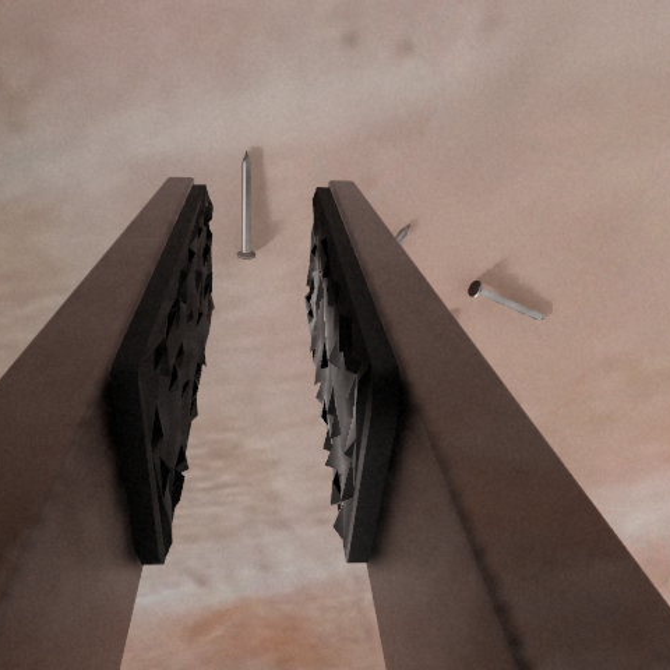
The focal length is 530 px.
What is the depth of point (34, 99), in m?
0.110
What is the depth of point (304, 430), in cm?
15.7
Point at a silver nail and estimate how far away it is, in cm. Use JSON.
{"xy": [244, 200], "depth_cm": 12.0}
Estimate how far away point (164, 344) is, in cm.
4.5
